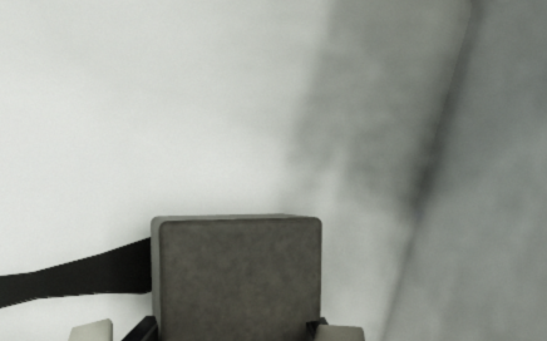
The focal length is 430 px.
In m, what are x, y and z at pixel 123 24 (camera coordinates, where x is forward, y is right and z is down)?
(0.148, -0.050, -0.046)

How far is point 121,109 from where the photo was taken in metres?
0.145

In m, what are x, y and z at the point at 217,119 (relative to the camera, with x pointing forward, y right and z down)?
(0.156, -0.021, -0.016)

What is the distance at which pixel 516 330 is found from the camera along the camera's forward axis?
119 millimetres

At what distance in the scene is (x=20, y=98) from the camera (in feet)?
0.446

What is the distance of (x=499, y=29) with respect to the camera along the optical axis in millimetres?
174

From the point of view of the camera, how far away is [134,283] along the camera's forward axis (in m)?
0.140

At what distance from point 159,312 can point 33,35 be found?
0.314 feet

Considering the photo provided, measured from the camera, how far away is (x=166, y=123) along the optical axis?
150 millimetres

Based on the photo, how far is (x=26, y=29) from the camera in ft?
0.454

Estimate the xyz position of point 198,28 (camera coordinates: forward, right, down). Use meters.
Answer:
(0.156, -0.027, -0.047)

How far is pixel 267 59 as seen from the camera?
16.3 cm

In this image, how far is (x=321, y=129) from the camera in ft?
0.553
